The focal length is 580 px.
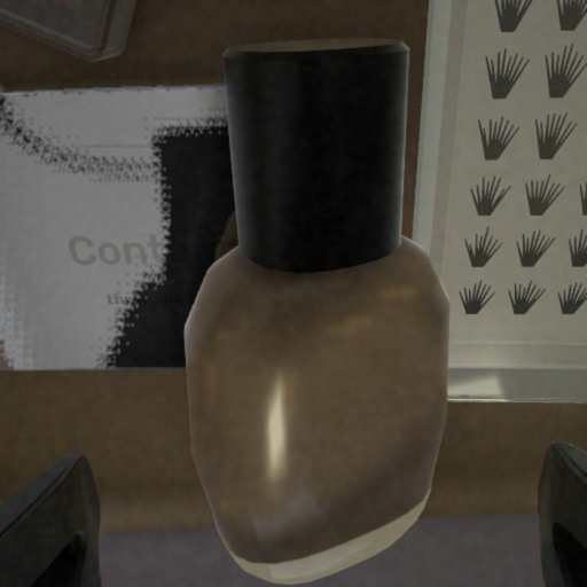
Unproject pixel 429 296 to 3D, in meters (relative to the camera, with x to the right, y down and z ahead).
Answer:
(0.023, 0.000, 0.100)

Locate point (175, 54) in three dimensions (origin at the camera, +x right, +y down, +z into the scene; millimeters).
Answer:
(-23, -47, 115)

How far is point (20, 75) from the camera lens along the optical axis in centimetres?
11.8

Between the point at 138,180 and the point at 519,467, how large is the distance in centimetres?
12.2

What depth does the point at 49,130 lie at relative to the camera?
0.346ft

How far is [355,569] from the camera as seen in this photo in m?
0.156

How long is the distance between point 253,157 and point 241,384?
0.035 metres

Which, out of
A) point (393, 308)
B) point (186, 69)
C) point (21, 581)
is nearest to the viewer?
point (21, 581)

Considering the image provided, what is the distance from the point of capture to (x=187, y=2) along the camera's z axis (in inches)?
4.35

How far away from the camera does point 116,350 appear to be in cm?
12.6

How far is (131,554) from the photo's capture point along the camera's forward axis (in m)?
0.169

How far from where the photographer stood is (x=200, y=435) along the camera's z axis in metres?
0.102

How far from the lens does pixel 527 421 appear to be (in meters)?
0.150

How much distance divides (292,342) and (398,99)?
0.039 metres

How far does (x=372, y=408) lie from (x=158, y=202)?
5.5cm

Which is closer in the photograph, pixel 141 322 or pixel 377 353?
pixel 377 353

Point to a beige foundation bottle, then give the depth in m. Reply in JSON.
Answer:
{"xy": [281, 422], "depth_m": 0.095}

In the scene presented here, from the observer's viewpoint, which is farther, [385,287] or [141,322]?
[141,322]
